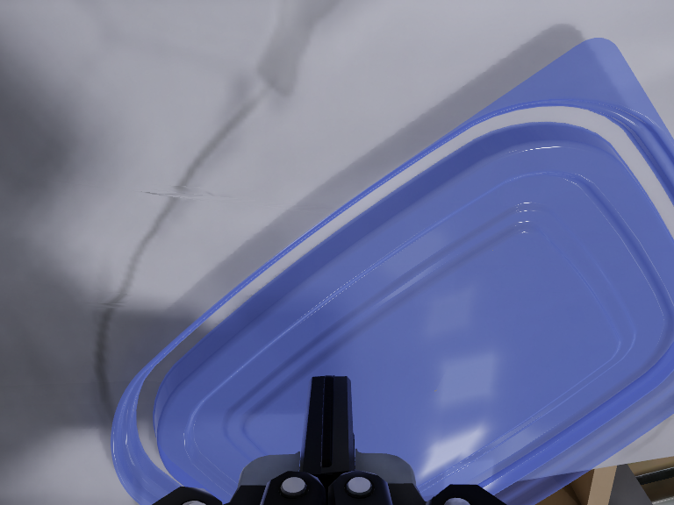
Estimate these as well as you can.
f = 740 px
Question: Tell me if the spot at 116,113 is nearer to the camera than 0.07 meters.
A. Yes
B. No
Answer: B

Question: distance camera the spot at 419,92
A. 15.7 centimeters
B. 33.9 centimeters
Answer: A

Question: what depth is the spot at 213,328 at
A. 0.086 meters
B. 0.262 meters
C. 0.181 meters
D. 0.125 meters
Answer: C

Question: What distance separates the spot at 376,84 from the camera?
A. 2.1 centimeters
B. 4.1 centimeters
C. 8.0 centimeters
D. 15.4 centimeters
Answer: D

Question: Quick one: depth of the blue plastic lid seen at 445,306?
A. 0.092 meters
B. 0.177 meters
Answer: B

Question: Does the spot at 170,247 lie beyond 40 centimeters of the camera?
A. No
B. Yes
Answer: A

